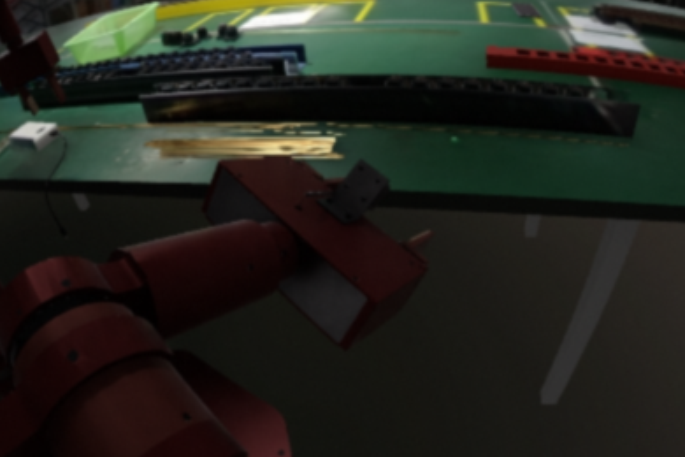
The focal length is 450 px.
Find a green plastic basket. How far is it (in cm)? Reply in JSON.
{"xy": [88, 48], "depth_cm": 116.0}
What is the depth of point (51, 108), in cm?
94.6
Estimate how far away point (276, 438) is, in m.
0.80
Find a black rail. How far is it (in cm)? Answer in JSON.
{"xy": [580, 113], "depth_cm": 66.7}
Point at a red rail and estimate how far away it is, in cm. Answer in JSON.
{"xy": [513, 60], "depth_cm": 88.8}
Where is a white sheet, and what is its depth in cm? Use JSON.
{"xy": [576, 34], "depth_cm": 111.1}
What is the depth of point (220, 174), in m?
0.28
